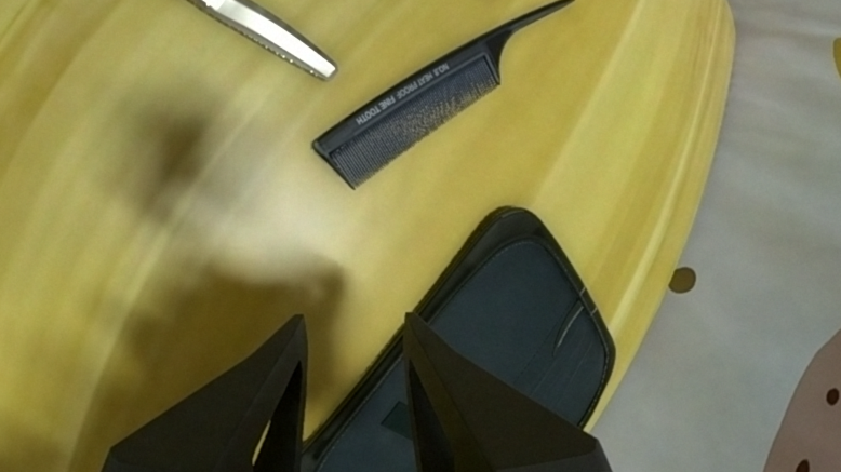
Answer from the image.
Question: Within 0.031 m, is the end effector aimed at the black tail comb?
Answer: nope

Question: What is the remaining forward travel for the fingers to reach the point at (123, 320) (metres)?
Answer: approx. 0.016 m

Question: My fingers vs the point at (123, 320): how far apart, left to right (metres)?
Answer: left by 0.097 m

Question: L/R offset to the point at (530, 324) from the tips (metres)?
Answer: right by 0.096 m

Question: Operator check: the point at (194, 7) left or right of TCP?
Answer: left

